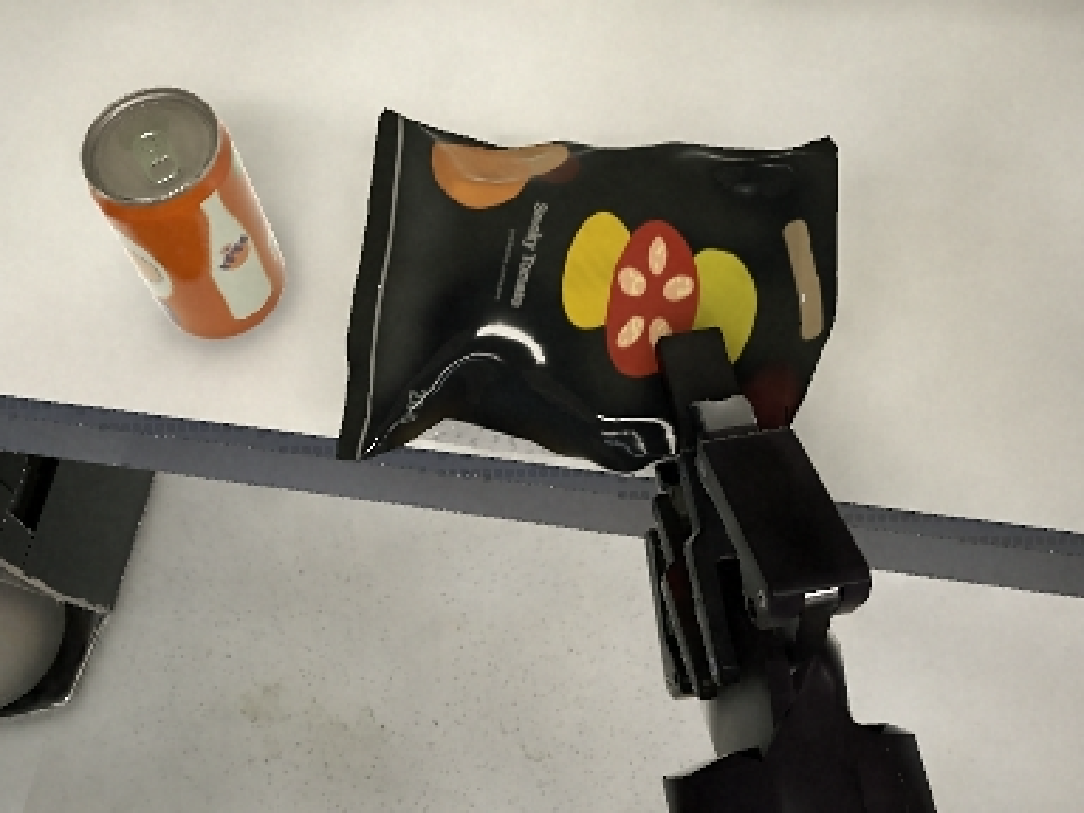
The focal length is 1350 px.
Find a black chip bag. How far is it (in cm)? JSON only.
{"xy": [599, 255], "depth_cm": 43.2}
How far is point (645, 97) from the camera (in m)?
0.61
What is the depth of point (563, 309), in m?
0.43
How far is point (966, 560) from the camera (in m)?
0.54
